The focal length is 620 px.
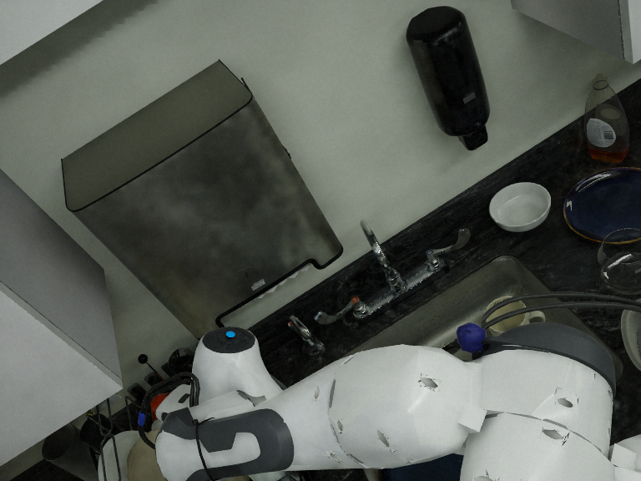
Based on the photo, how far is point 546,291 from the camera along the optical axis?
1357 millimetres

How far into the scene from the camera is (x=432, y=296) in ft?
4.712

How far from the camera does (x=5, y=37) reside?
65.2 cm

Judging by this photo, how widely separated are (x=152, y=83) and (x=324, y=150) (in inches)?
14.40

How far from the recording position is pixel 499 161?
1.456 metres

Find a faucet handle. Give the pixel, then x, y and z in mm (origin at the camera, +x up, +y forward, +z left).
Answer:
(464, 238), at (5, 1395, -322)

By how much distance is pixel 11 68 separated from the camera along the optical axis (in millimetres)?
967

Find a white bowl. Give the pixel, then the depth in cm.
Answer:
[517, 205], 149.4 cm

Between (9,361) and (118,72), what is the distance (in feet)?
1.582

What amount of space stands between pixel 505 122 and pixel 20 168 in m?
0.991

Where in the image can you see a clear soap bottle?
(604,112)

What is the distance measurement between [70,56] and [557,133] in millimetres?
1066

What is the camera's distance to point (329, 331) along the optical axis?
149.1 cm

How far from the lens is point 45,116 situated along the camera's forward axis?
102.6 cm

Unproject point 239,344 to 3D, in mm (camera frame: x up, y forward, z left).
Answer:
(-135, 812, 105)

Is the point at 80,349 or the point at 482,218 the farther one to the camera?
the point at 482,218

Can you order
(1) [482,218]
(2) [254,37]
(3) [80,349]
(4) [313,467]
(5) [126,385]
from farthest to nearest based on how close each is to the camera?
(1) [482,218] > (5) [126,385] > (2) [254,37] > (3) [80,349] > (4) [313,467]

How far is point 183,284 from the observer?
3.520ft

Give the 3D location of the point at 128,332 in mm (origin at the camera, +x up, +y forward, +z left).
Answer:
(-198, 1339, 411)

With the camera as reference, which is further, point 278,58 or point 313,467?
point 278,58
